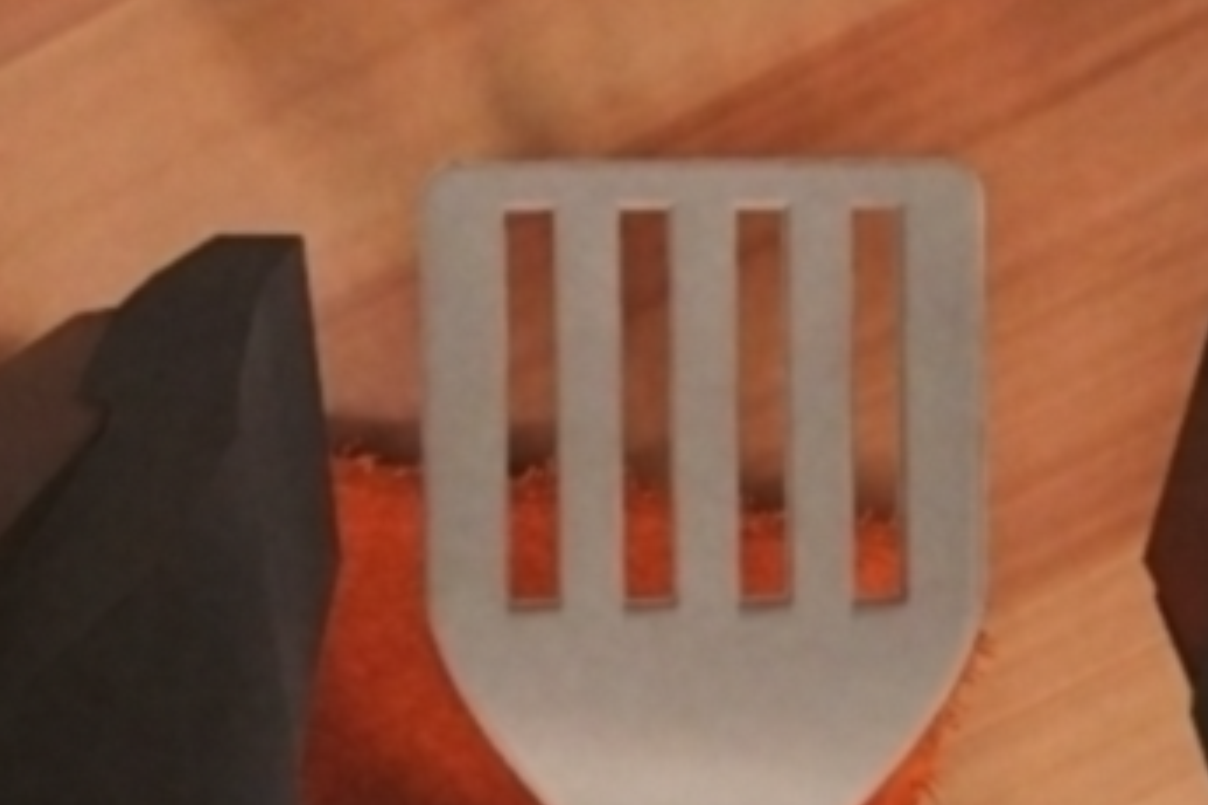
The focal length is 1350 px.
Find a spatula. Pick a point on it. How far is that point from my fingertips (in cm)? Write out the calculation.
Where the fingertips would meet: pixel (747, 395), depth ≈ 8.0 cm
Spatula: pixel (579, 701), depth ≈ 7.9 cm
Forward = object depth - fingertip depth = 7.9 - 8.0 = -0.1 cm
Right of the fingertips ≈ -1.0 cm
Down from the fingertips ≈ 1.8 cm
Total distance = sqrt(forward^2 + right^2 + down^2) = sqrt((-0.1)^2 + (-1.0)^2 + 1.8^2) = 2.1 cm
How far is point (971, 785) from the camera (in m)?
0.138
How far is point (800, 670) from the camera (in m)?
0.080
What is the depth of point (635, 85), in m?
0.109
